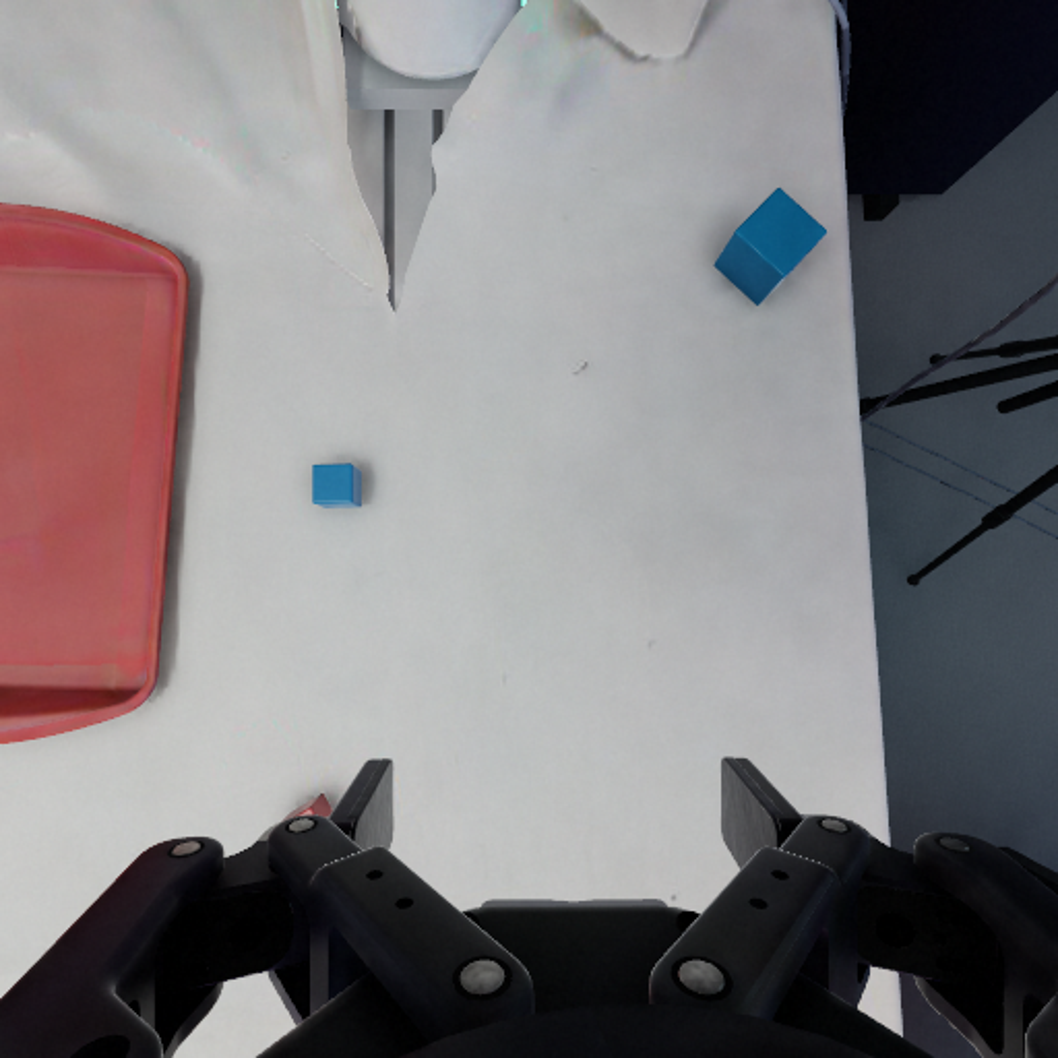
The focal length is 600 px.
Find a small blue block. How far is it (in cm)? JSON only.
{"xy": [341, 480], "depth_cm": 43.6}
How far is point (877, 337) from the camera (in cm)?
127.7
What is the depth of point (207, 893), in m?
0.103
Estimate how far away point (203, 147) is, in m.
0.481
